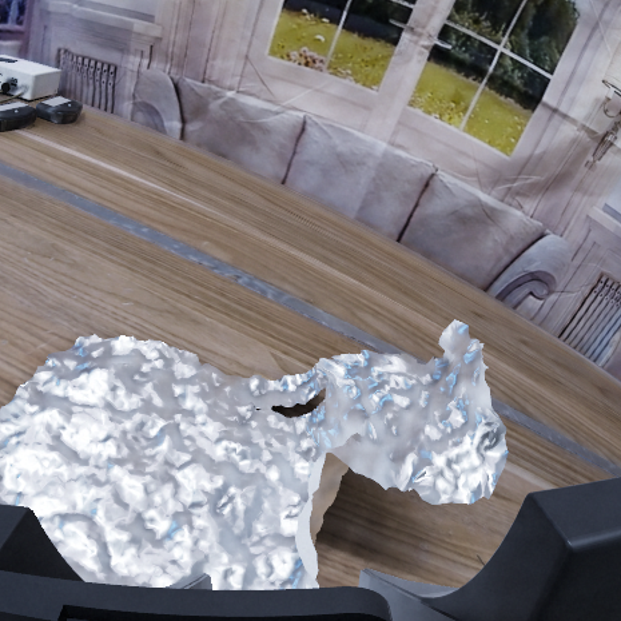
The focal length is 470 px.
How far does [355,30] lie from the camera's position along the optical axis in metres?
0.523

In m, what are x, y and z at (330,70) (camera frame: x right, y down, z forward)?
(0.030, -0.312, 0.564)

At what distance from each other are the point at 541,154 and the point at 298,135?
33.2cm

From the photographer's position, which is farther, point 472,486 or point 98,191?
point 98,191

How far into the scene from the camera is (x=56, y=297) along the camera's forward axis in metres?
0.330

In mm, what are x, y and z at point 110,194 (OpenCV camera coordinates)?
(-214, -129, 472)

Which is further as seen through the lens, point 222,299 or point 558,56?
point 558,56

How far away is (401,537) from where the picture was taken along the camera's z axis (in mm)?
294

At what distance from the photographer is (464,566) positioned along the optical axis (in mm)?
293

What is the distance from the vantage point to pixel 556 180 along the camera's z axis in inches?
23.48

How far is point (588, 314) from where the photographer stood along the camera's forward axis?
68.4 centimetres

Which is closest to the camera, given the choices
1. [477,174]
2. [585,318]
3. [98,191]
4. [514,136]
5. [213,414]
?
[213,414]

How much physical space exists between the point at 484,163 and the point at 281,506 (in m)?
0.523

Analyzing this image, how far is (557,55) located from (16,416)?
0.680 meters

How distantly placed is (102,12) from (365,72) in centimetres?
39.1

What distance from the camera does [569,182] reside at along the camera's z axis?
0.596m

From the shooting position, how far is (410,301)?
55.2cm
